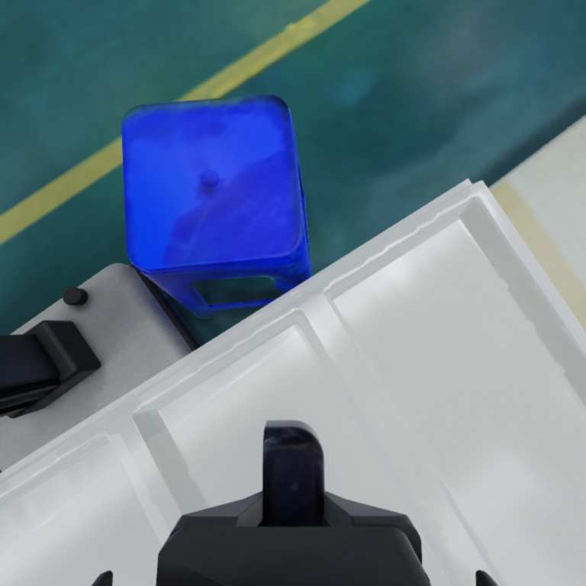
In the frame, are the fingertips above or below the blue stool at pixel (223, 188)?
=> Below.
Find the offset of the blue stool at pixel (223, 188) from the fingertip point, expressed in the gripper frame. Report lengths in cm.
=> Left 10.2 cm / up 29.1 cm / forward 27.4 cm.
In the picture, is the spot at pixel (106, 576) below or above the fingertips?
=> Below.
